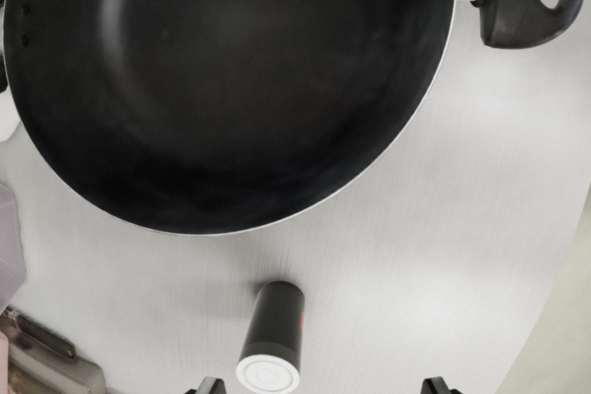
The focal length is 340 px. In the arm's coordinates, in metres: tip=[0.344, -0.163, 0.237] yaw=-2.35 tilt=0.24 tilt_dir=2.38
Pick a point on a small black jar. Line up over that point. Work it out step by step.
Small black jar: pixel (287, 325)
Going straight down, the gripper lands at: (322, 241)
Error right in the image ≈ -0.025 m
Error up in the image ≈ -0.037 m
Image right, in the arm's axes = (cos(yaw), sin(yaw)) = (cos(-2.35), sin(-2.35)) = (-0.703, -0.711)
Image up, in the arm's axes = (-sin(yaw), cos(yaw)) = (0.711, -0.703)
Move = error right × image right + error up × image up = -0.025 × (-0.703, -0.711) + (-0.037) × (0.711, -0.703) = (-0.009, 0.044) m
Target = tip + move = (0.344, -0.163) + (-0.009, 0.044) = (0.335, -0.119) m
Length of the move = √((-0.009)² + 0.044²) = 0.045 m
Lined up before moving (within 0.02 m)? 0.045 ≥ 0.02, so no
